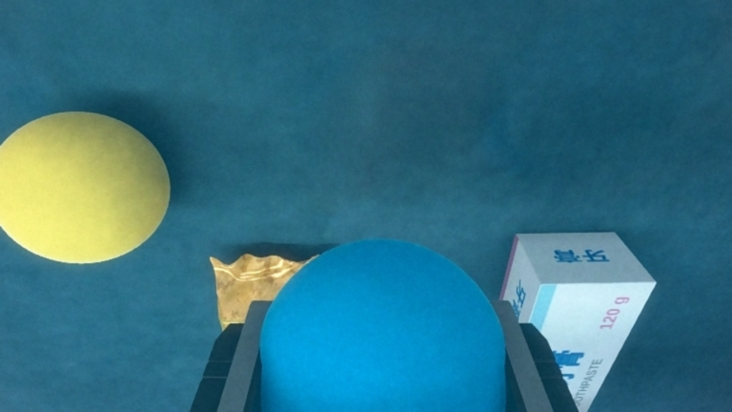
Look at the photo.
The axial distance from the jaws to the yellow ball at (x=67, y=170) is 5.6 centimeters.
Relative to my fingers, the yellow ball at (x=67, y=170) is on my left.
